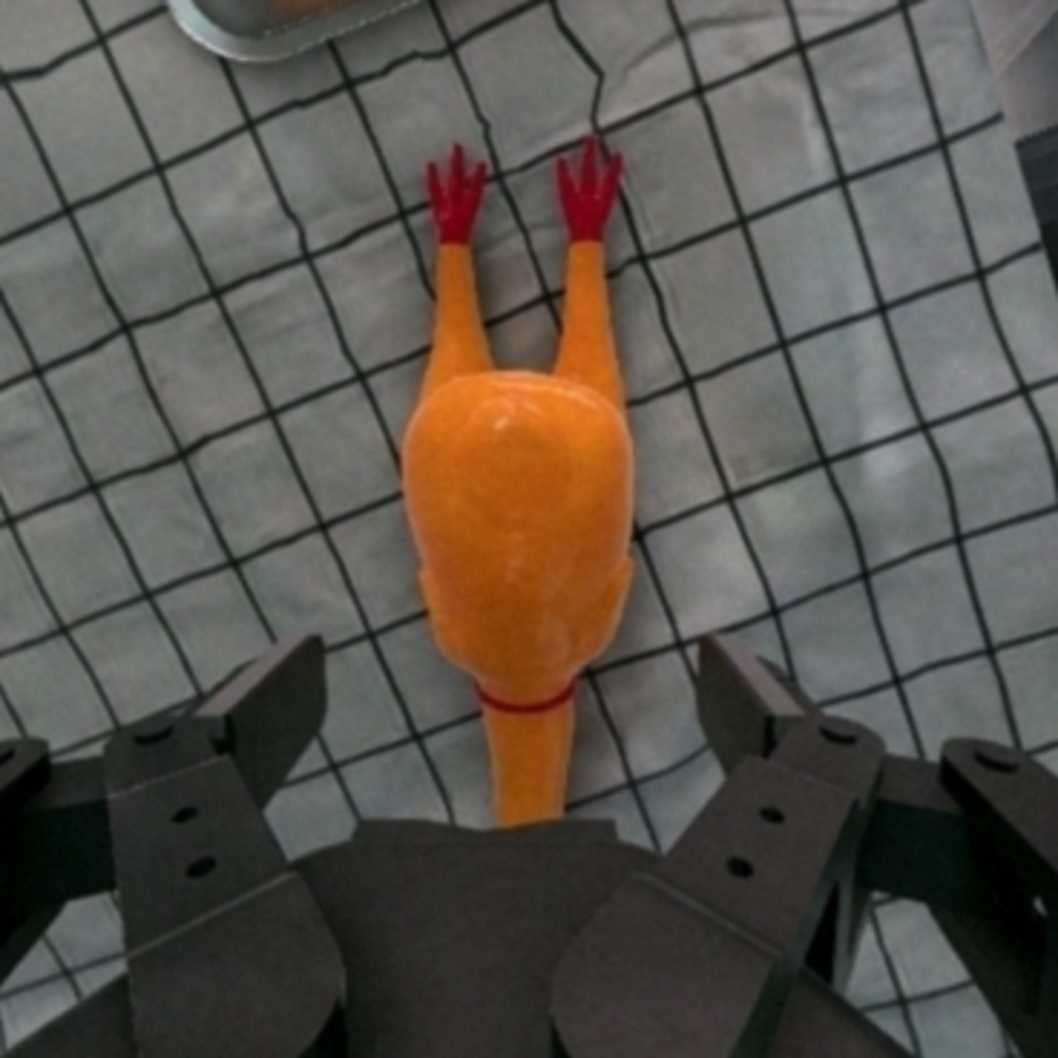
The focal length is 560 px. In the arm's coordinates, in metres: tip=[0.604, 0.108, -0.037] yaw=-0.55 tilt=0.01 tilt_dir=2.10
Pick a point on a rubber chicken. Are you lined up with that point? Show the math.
Rubber chicken: at (518, 464)
Where the gripper would land: (519, 618)
Error right in the picture: about 0.001 m
Error up in the picture: about 0.046 m
Picture right, in the arm's axes = (cos(yaw), sin(yaw)) = (cos(-0.55), sin(-0.55)) = (0.853, -0.523)
Picture up, in the arm's axes = (-sin(yaw), cos(yaw)) = (0.523, 0.853)
Move = error right * picture right + error up * picture up = 0.001 * (0.853, -0.523) + 0.046 * (0.523, 0.853) = (0.025, 0.039) m
New position = tip + move = (0.604, 0.108) + (0.025, 0.039) = (0.629, 0.147) m
Distance to move = sqrt(0.025^2 + 0.039^2) = 0.046 m
Lined up (within 0.02 m)? 0.046 >= 0.02, so no
